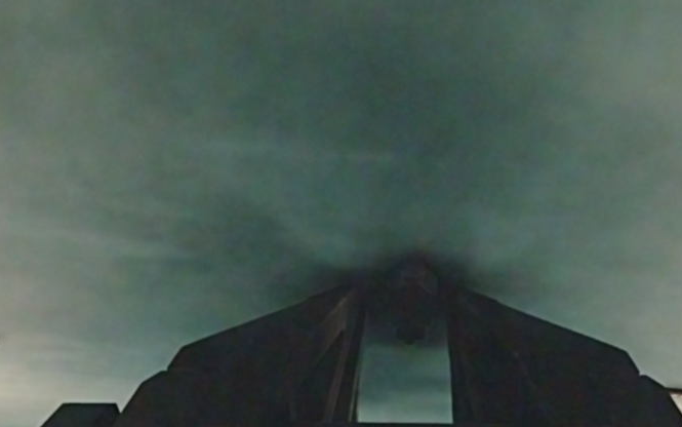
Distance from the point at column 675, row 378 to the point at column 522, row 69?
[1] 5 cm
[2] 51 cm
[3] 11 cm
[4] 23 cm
[4]
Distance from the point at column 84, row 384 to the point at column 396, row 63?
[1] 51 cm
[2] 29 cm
[2]
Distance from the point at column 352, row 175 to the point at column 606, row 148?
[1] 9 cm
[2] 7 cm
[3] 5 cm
[2]
